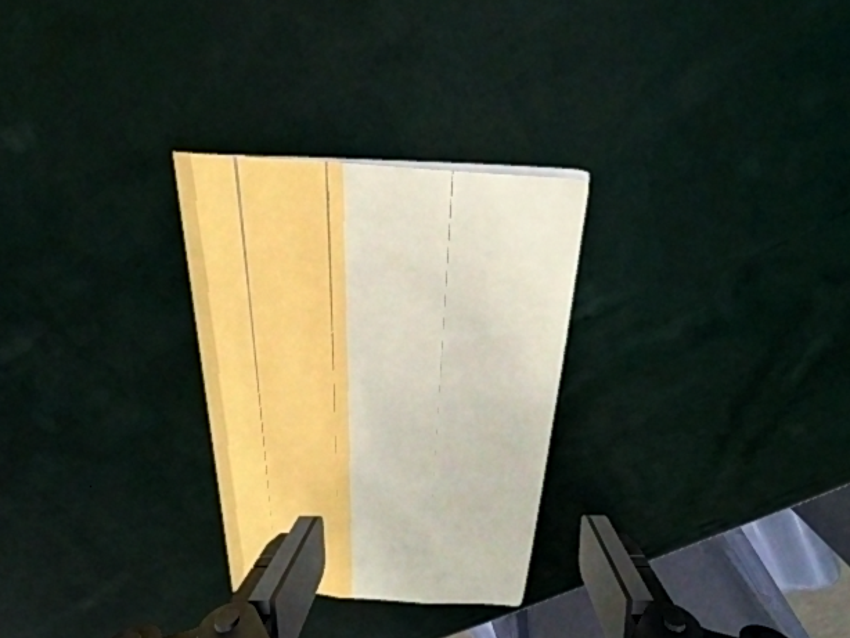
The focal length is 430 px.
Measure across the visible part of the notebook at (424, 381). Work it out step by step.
Actual size ≈ 15.3 cm
Edge pixels: (203, 373), (557, 387)
Apparent size = √((557 − 203)² + (387 − 373)²) = 354 px
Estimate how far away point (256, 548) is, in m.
0.216
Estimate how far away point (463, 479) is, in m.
0.199
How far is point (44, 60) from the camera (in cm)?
15.5
